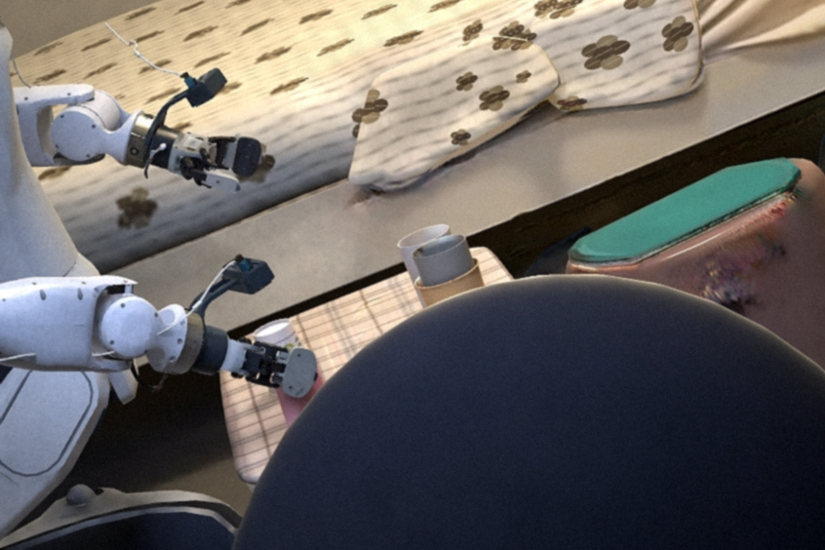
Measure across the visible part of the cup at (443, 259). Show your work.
Physical size ~ 7.1 cm
Endpoints: (416, 269), (469, 251)
Size in pixels = sqrt((469 - 416)**2 + (269 - 251)**2) = 56 px
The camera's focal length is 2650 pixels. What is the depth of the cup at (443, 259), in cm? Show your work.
Distance = focal length * physical size / size in pixels = 2650 * 7.1 / 56 = 336.0 cm
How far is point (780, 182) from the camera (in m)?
3.71
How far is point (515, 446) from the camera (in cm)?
248.6
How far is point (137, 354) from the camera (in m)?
3.06
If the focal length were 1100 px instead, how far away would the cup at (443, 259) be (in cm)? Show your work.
Distance = focal length * physical size / size in pixels = 1100 * 7.1 / 56 = 139.5 cm
